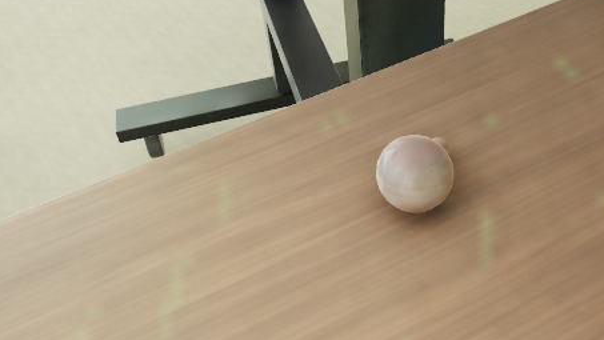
Give me the depth of the point at [79, 256]. Its depth is about 338 millimeters.
The point at [556, 252] to the sphere-shaped toy at [416, 179], how far? My estimate is 68 millimeters.
Work out whether the sphere-shaped toy at [416, 179] or the point at [226, 122] is the more distant one. The farther one is the point at [226, 122].
Distance between the point at [79, 256] and the point at [500, 27] please Around 286 millimeters.
depth from camera for the point at [500, 27] I'd estimate 447 millimeters.
By how much does the camera's distance to the point at [98, 146] exceed its distance to the point at [552, 172]? I'd say 1063 millimeters.
What distance is the point at [98, 135] from the camera at? Approximately 1431 millimeters.
